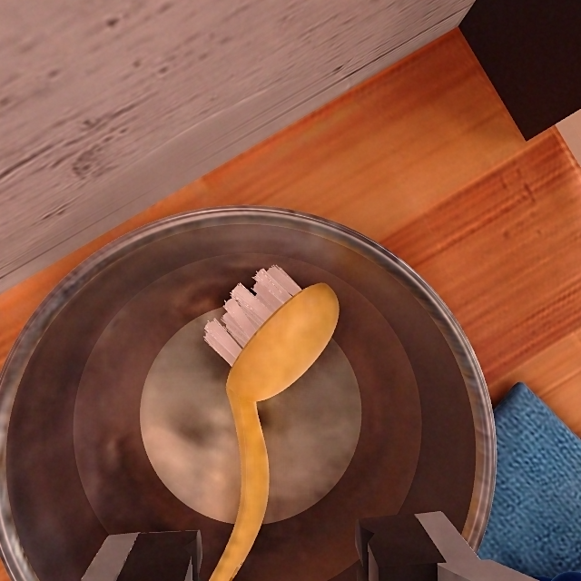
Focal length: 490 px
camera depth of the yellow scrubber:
12.0 centimeters
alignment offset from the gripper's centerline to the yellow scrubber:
0.1 centimeters to the left and 3.9 centimeters up
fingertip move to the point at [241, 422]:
0.8 centimeters to the left, 1.1 centimeters up and 4.4 centimeters forward
